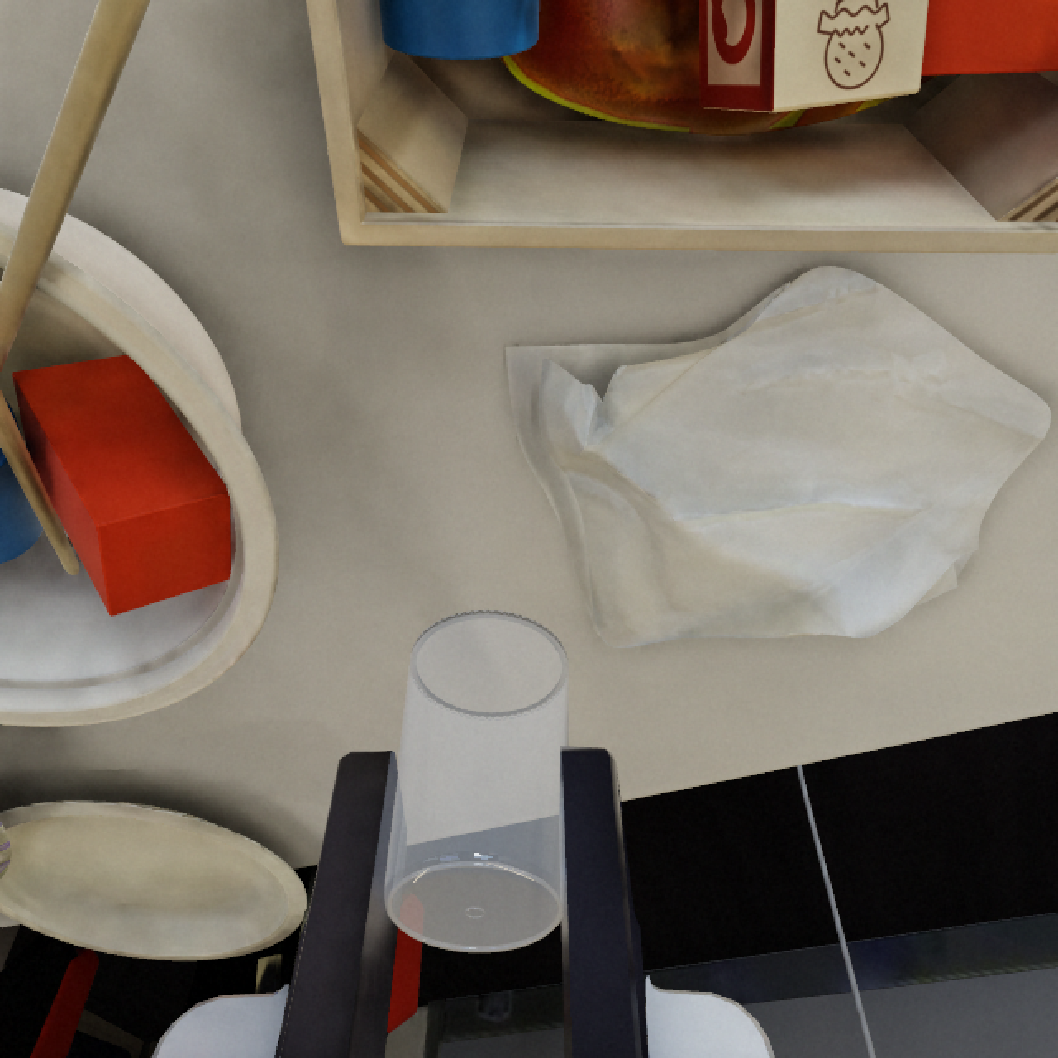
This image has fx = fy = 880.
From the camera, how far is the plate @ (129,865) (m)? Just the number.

0.411

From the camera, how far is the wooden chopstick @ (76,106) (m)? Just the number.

0.097

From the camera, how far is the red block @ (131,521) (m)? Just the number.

0.187

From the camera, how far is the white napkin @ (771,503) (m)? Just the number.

0.250

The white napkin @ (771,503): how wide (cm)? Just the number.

13.6

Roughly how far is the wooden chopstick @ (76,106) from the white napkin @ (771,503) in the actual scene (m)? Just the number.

0.198

